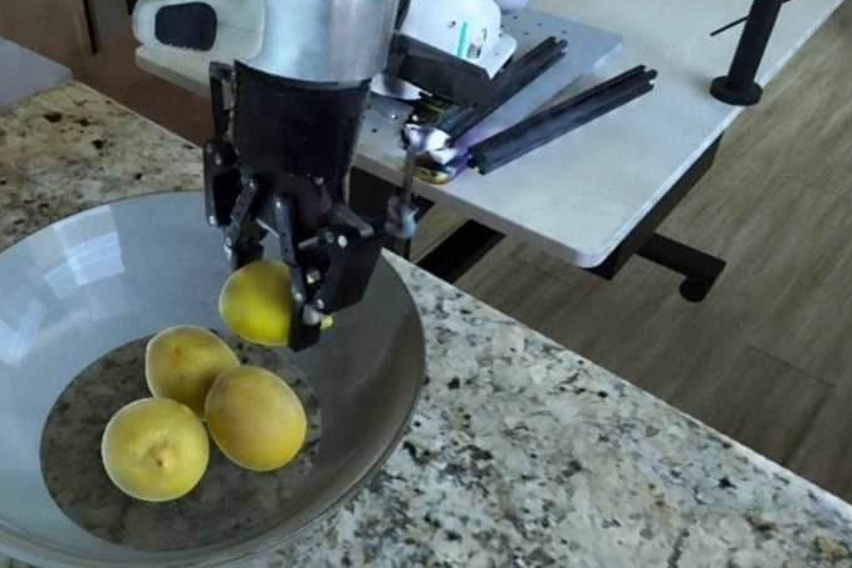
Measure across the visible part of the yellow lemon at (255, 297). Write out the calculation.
Real size ≈ 5.1 cm
Endpoints: (250, 340), (261, 260)
Size in pixels = √((261 − 250)² + (340 − 260)²) = 81 px
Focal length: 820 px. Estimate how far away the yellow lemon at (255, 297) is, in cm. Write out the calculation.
Depth = focal length × real size / size in pixels = 820 × 5.1 / 81 = 51.6 cm
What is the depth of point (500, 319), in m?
0.635
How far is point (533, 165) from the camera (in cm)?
90.8
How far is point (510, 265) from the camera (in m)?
2.112
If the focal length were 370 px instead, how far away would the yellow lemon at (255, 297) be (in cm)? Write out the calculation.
Depth = focal length × real size / size in pixels = 370 × 5.1 / 81 = 23.3 cm
